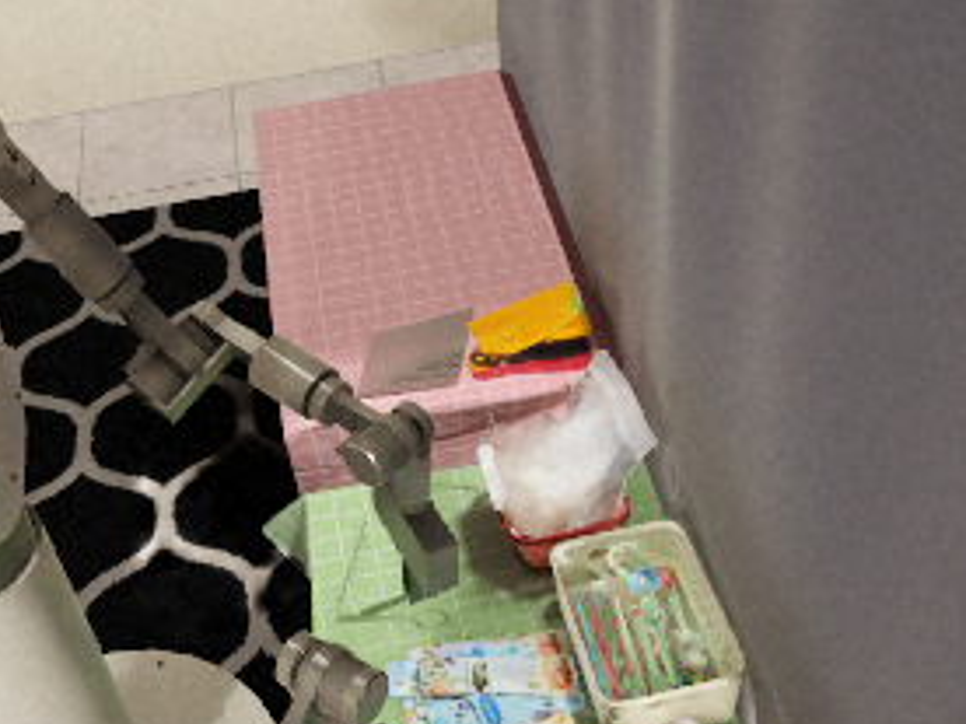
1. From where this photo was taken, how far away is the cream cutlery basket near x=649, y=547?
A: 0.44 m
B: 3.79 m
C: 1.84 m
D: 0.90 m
C
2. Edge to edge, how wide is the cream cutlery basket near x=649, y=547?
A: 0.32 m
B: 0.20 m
B
